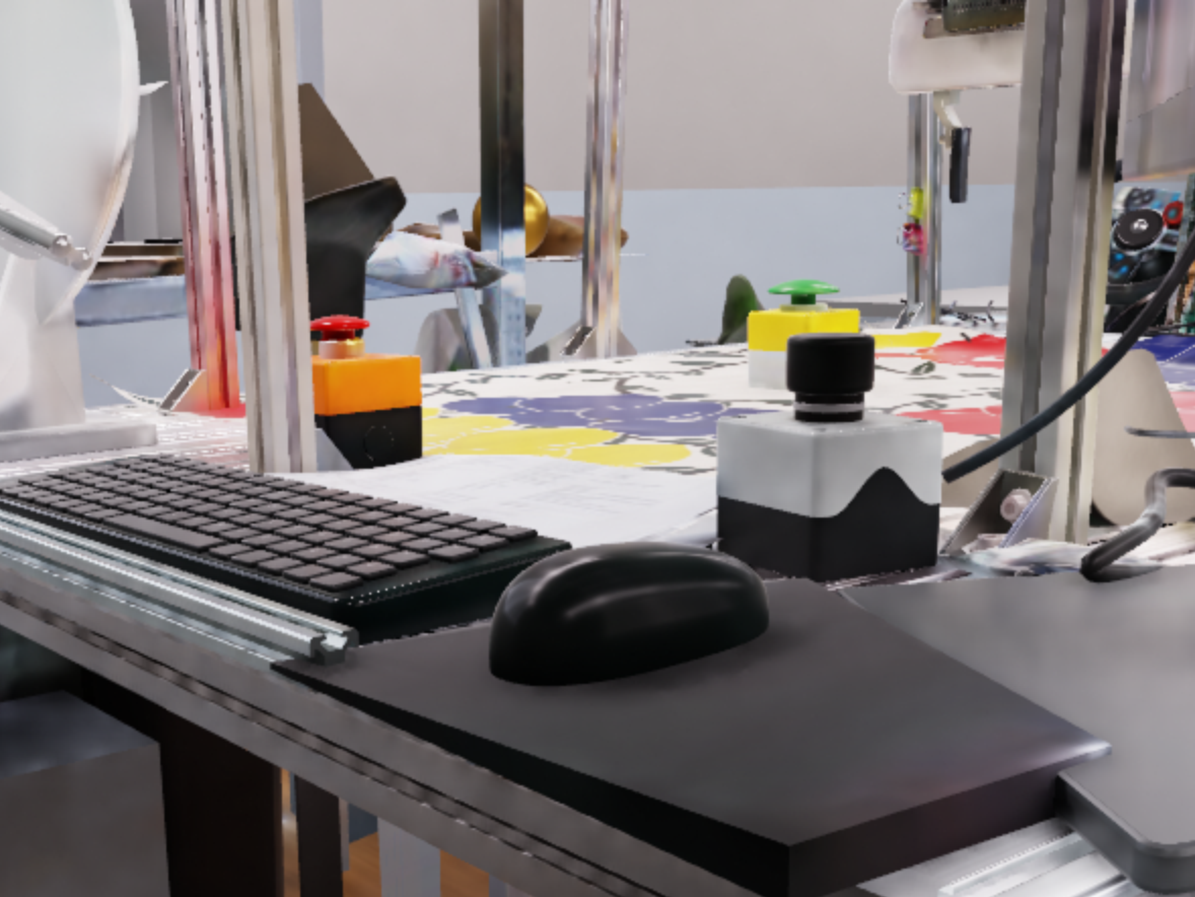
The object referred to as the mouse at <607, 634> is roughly 9.6 cm long.
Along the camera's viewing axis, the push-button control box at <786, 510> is 67.2 cm out.
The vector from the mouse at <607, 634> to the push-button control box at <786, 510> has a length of 20.8 cm.
